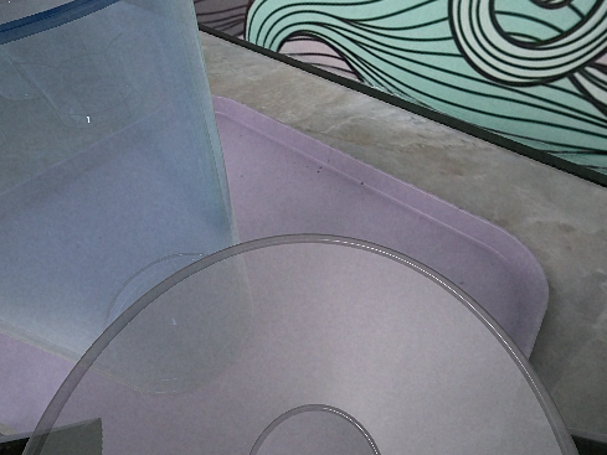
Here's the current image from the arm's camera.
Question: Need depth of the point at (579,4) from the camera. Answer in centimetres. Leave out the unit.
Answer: 20.2

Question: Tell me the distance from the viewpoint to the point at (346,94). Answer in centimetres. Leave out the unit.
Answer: 28.8

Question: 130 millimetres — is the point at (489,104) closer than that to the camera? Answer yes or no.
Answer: no

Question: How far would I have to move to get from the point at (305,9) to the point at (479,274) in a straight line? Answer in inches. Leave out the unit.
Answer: 11.5

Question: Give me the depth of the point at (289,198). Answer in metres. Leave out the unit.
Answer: 0.212

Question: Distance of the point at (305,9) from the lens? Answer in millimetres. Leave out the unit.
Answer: 326

